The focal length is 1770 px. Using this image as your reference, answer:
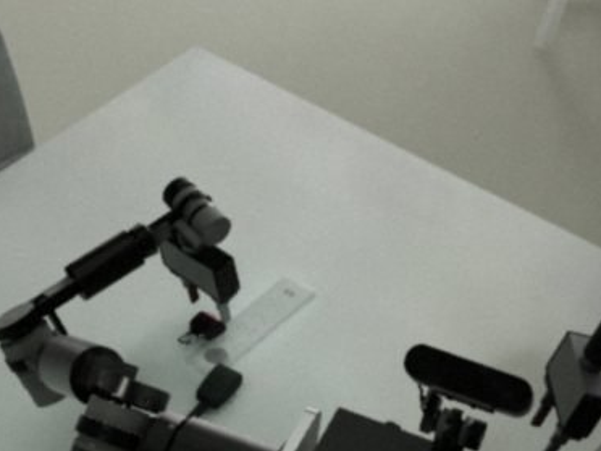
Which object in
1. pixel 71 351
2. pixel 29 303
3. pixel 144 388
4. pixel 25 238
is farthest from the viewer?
pixel 25 238

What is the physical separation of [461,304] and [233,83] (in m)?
0.765

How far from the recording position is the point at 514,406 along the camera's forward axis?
2.079 m

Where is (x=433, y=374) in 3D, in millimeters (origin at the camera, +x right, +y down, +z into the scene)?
(159, 177, 2104)

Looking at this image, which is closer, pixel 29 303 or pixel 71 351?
pixel 71 351

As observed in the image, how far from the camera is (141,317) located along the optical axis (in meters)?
3.086

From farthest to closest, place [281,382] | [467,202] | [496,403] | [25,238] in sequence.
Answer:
1. [467,202]
2. [25,238]
3. [281,382]
4. [496,403]

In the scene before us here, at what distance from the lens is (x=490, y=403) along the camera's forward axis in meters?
2.085

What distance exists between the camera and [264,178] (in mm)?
3422

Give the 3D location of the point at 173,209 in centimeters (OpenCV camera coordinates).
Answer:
(-19.9, -2.5, 277.5)

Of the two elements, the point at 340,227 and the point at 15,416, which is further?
the point at 340,227

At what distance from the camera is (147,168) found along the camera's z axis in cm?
340.9

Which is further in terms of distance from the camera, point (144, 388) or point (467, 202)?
point (467, 202)

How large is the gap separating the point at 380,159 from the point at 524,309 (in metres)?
0.483

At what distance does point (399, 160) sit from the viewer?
3.509m

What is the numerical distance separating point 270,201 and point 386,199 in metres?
0.227

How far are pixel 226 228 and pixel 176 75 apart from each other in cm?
95.5

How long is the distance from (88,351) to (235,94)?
125.1 cm

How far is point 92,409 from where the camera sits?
2328 millimetres

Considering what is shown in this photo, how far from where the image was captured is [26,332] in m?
2.678

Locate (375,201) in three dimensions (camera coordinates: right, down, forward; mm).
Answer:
(144, -47, 3402)

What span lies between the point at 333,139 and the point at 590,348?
1041mm

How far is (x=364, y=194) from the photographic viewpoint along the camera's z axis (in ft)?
11.202
